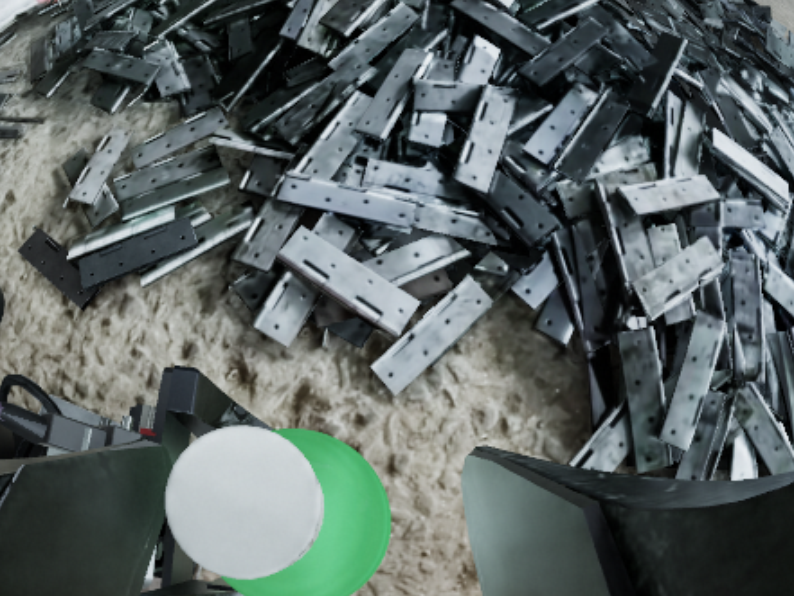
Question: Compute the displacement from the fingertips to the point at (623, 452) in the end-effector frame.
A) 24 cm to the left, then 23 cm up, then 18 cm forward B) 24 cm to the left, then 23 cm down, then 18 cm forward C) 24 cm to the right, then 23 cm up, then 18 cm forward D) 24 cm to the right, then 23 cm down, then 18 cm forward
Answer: D

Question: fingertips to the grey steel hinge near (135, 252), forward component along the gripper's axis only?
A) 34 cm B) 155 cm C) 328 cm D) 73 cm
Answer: A

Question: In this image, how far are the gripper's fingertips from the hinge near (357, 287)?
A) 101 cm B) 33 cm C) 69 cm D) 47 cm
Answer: B

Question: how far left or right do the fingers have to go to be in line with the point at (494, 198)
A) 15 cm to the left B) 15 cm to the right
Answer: B

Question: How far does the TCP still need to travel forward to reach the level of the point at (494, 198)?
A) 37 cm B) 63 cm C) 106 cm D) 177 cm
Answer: A

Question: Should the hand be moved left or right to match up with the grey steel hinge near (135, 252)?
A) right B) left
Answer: B

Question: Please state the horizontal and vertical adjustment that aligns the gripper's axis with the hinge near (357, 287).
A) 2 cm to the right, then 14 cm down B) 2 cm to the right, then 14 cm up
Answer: A

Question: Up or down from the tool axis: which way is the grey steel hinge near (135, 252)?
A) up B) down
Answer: B

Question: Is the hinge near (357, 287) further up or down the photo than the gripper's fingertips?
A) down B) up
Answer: B

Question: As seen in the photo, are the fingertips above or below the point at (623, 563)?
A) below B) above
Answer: B

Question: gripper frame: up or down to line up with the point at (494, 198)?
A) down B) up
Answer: A

